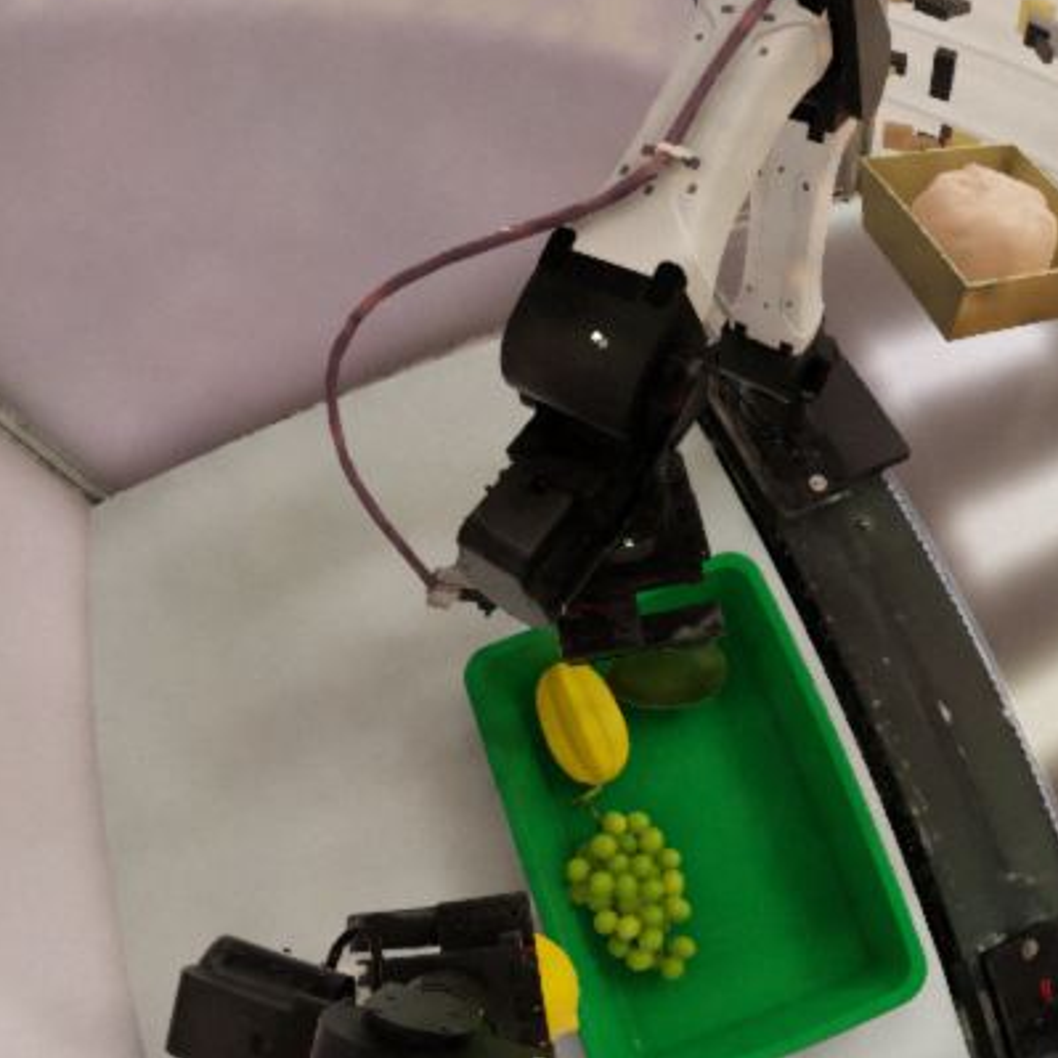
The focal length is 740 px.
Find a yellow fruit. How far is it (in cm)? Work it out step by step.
Pixel: (589, 714)
Endpoints: (553, 665), (610, 779)
Size in pixels = sqrt((610 - 553)^2 + (779 - 665)^2) = 127 px
Actual size ≈ 10.2 cm
Depth = focal length * actual size / size in pixels = 740 * 10.2 / 127 = 59.4 cm
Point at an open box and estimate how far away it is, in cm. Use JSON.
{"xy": [902, 237], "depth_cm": 65.5}
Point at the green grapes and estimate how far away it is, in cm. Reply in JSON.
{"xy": [629, 873], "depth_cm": 53.2}
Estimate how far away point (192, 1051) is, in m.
0.226
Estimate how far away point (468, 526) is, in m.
0.330
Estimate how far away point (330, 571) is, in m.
0.745
